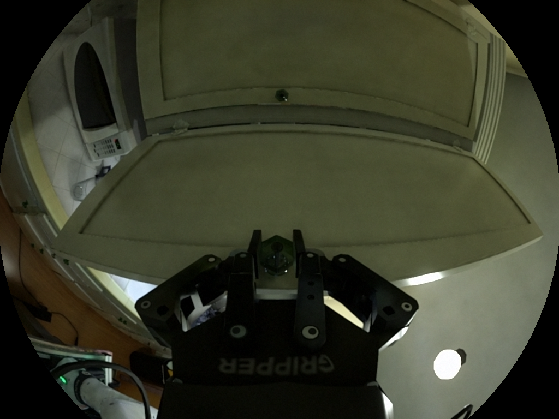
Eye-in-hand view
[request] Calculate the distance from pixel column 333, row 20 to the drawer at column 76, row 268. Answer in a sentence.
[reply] The real-world distance between pixel column 333, row 20 and the drawer at column 76, row 268 is approximately 1207 mm.
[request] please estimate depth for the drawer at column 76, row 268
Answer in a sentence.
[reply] Seen from the camera, the drawer at column 76, row 268 lies at a depth of 468 mm.
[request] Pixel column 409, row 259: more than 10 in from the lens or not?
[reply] no
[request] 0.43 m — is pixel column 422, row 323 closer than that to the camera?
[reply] no
